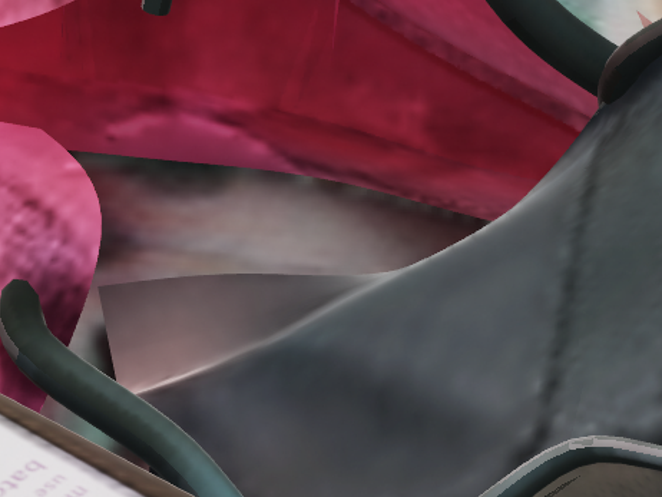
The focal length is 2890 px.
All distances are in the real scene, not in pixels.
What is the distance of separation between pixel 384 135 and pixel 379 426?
9.3 cm

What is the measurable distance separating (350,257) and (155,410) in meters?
0.08

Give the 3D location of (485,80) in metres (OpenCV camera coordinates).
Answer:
(0.024, -0.026, 0.451)

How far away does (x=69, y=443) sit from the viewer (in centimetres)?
35.4

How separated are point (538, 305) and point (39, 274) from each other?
0.226 ft

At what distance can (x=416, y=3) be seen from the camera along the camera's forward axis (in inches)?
17.44

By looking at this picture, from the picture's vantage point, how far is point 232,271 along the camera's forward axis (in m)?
0.45

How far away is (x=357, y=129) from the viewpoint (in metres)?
0.45

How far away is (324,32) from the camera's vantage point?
0.45m

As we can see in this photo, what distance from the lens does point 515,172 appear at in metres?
0.45

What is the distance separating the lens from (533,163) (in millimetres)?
450

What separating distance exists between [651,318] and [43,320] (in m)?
0.08

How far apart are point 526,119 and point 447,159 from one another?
0.01m

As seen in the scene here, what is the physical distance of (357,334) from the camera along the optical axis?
1.246ft

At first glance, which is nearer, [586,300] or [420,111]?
[586,300]

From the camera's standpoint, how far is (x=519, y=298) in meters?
0.37

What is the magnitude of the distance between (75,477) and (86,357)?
79mm

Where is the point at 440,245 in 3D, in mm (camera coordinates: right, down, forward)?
(17, 0, 456)

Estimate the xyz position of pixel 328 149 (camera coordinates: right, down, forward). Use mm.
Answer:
(0, -16, 457)
